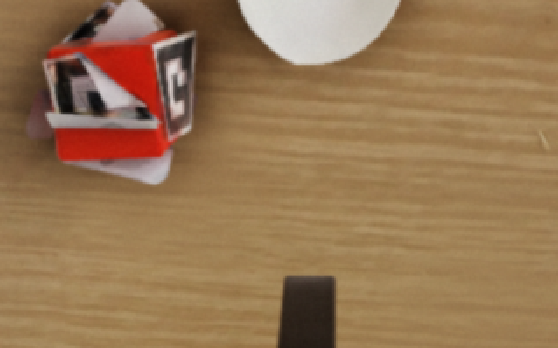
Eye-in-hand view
Seen from the camera, the point at column 102, row 55 lies at a depth of 320 millimetres.
The point at column 217, row 46 is at a depth of 350 millimetres.
From the viewpoint of this photo, the point at column 462, row 126 is 350 millimetres away.
